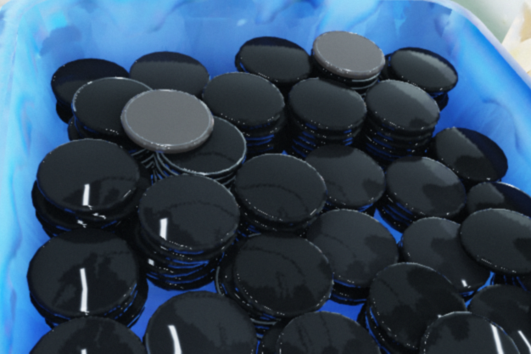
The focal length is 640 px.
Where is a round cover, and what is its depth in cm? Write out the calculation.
Pixel: (158, 118)
Edges: (121, 121), (213, 121)
Size in the image = 213 - 121 = 92 px
Real size ≈ 3.7 cm
Distance = focal length * real size / size in the image = 640 * 3.7 / 92 = 25.7 cm
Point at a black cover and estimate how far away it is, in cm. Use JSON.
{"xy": [287, 268], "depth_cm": 22.6}
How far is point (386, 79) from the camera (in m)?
0.32
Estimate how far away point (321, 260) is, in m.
0.23
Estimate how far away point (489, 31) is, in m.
0.34
